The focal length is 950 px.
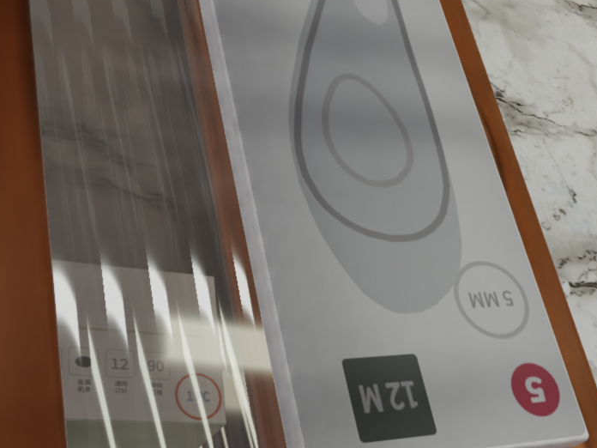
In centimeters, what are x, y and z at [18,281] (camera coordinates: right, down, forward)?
(-5.3, 1.1, 18.2)

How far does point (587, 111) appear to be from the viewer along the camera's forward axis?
577 mm

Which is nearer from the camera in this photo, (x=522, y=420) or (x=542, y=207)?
(x=522, y=420)

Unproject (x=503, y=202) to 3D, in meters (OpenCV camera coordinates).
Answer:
(0.051, -0.005, 0.236)

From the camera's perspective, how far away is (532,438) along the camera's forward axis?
20.4 cm

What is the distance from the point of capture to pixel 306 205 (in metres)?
0.214

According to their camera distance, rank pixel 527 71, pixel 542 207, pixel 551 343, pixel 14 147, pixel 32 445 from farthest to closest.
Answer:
pixel 527 71 → pixel 542 207 → pixel 551 343 → pixel 14 147 → pixel 32 445

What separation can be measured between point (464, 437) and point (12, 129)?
0.374ft

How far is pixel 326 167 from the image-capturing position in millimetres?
221

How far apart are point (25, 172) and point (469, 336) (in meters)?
0.102

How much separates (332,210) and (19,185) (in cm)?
6.8

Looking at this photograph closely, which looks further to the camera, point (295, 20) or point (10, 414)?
point (295, 20)

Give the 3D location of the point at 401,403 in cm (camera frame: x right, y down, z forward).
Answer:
(2.2, 3.7, 19.7)

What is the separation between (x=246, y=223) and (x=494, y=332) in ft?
0.202

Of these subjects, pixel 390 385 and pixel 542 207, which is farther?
pixel 542 207

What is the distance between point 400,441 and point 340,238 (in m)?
0.047

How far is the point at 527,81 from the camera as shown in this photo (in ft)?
1.850

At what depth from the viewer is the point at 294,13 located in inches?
9.58

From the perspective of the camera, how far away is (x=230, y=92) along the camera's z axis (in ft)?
0.731

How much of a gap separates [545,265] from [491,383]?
0.048 metres

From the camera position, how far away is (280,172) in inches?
8.50

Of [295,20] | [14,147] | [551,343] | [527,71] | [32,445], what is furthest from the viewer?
[527,71]

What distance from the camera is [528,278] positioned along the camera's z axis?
0.226 m
